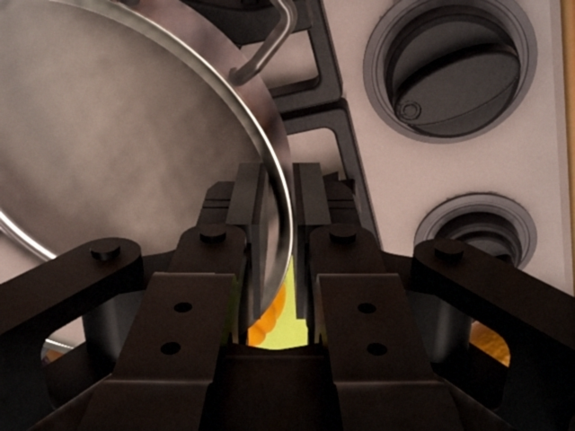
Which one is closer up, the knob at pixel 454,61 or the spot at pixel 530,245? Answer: knob at pixel 454,61
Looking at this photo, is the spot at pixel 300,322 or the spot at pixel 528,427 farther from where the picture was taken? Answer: spot at pixel 300,322
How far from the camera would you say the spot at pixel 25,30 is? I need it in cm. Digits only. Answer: 15.9
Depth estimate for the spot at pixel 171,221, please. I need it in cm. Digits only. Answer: 18.7
